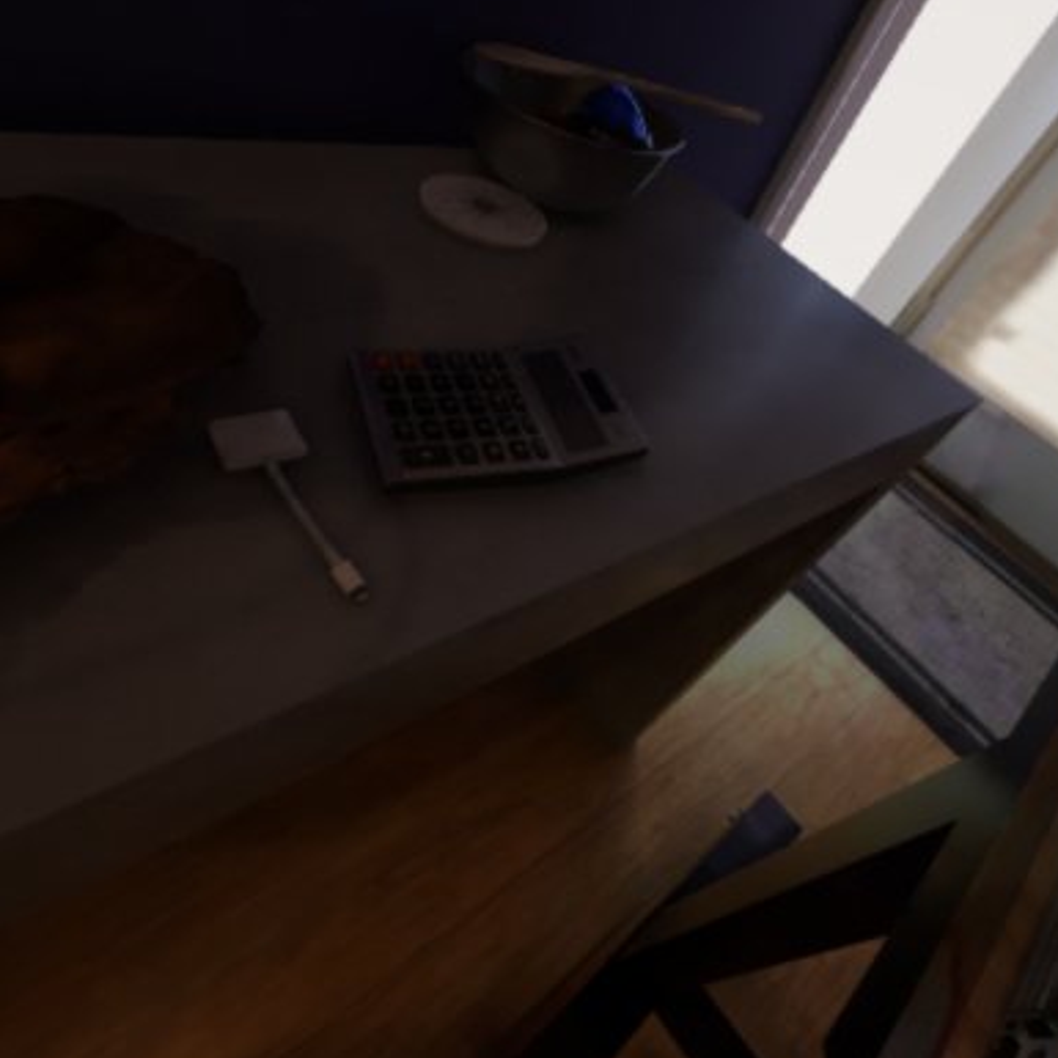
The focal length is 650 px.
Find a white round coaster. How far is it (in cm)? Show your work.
Location: (446, 199)
Edges: (417, 190), (543, 232)
Span in pixels = √((543 - 417)² + (232 - 190)²) = 133 px
Real span ≈ 10.3 cm
Depth = focal length · real span / span in pixels = 650 · 10.3 / 133 = 50.3 cm
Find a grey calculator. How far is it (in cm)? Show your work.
Location: (460, 413)
Edges: (362, 423), (626, 406)
Span in pixels = √((626 - 362)² + (423 - 406)²) = 265 px
Real span ≈ 14.4 cm
Depth = focal length · real span / span in pixels = 650 · 14.4 / 265 = 35.3 cm
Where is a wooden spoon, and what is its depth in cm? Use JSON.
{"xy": [496, 53], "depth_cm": 54.9}
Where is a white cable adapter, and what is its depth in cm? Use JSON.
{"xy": [248, 449], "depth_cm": 29.8}
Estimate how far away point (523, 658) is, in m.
0.363
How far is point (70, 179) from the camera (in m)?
0.405
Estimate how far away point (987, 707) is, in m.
1.405
